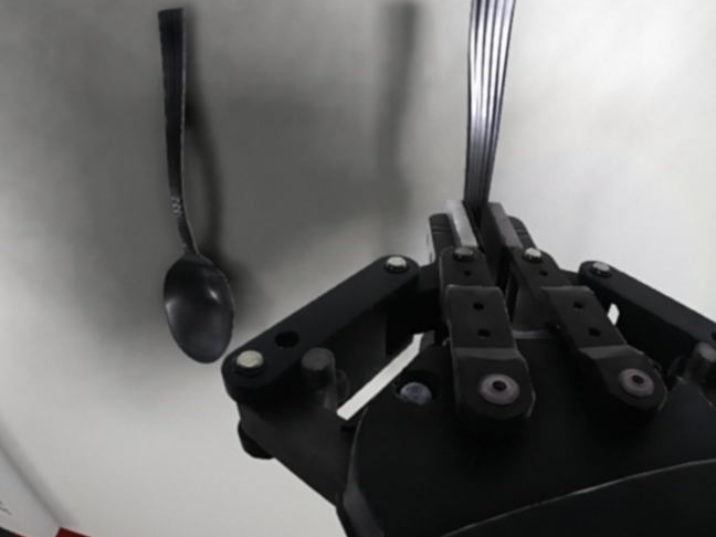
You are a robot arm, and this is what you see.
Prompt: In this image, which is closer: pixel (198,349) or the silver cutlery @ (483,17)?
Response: Going with the silver cutlery @ (483,17).

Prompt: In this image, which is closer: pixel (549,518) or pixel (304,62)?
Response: Going with pixel (549,518).

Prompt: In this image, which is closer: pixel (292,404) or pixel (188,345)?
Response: Going with pixel (292,404).

